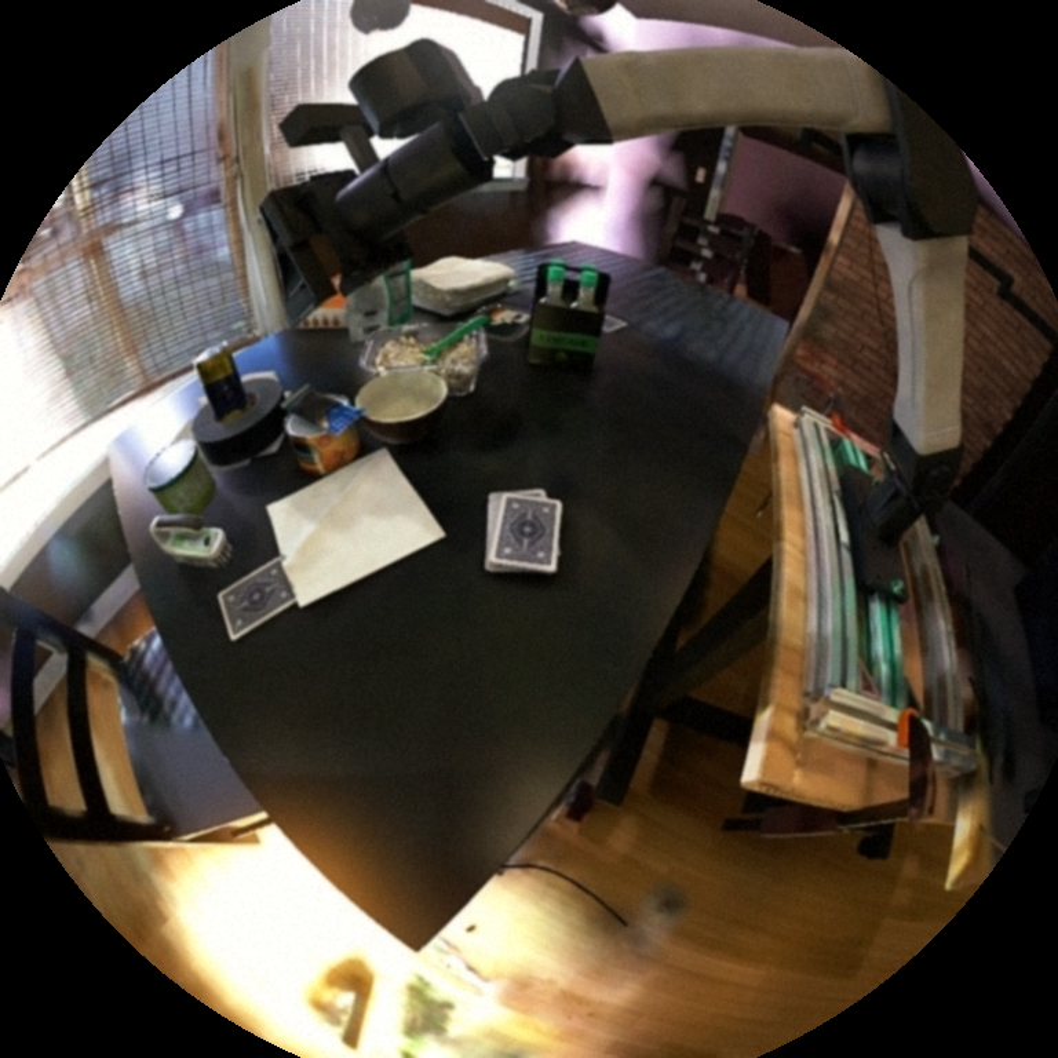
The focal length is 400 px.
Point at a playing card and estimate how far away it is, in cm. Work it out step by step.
Pixel: (529, 525)
Opposite edges: (496, 527), (557, 535)
Apparent span = √((557 - 496)² + (535 - 527)²) = 62 px
True span ≈ 6.2 cm
Distance from the camera = focal length × true span / apparent span = 400 × 6.2 / 62 = 40.0 cm
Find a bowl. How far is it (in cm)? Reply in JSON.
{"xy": [407, 422], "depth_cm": 41.2}
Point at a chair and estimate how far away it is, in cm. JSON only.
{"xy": [160, 754], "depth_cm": 40.2}
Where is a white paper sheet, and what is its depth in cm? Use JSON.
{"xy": [362, 509], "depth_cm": 40.7}
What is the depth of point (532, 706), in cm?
30.4
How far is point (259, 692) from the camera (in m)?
0.277
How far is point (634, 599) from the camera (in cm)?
37.3
